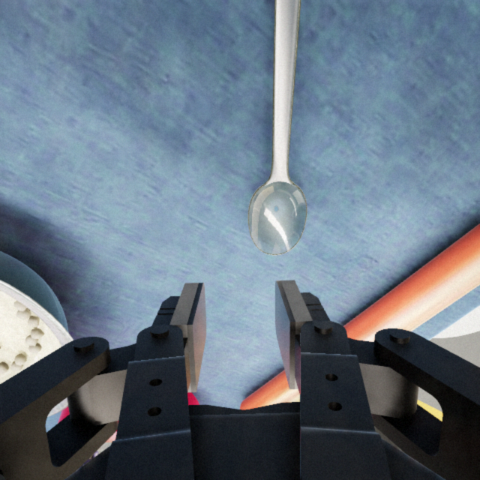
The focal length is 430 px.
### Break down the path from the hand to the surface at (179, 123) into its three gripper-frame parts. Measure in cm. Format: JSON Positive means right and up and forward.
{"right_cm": -2.6, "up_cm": 6.6, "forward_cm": 5.5}

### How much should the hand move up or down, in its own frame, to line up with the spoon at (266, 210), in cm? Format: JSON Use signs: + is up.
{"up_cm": 2.4}

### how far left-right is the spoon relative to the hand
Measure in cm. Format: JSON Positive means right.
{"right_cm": 1.4}

